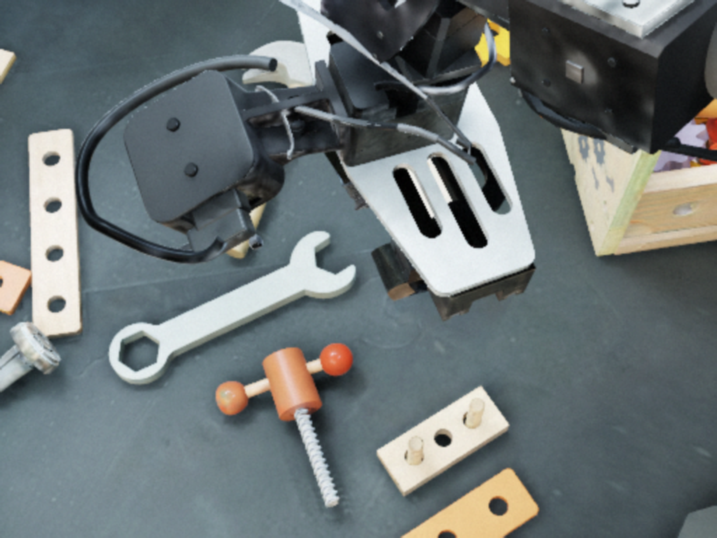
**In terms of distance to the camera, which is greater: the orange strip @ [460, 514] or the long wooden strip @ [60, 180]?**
the long wooden strip

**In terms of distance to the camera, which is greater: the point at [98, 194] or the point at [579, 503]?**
the point at [98, 194]

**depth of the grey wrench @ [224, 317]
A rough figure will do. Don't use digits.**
sixty-seven centimetres

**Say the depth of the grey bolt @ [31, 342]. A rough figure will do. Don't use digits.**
sixty-four centimetres

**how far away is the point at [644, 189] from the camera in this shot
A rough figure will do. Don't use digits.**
sixty-three centimetres

